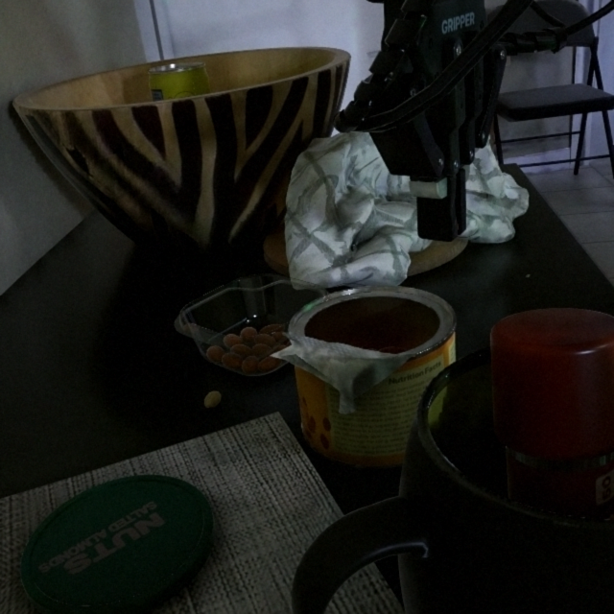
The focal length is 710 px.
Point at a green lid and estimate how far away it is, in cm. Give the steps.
Position in the image: (118, 541)
Endpoints: (26, 544), (213, 544)
Apparent size = 213 - 26 = 187 px
Real size: about 8.7 cm
Depth = focal length * real size / apparent size = 710 * 8.7 / 187 = 33.0 cm
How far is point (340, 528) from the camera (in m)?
0.20
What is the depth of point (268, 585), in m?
0.29
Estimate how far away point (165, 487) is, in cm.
34.8
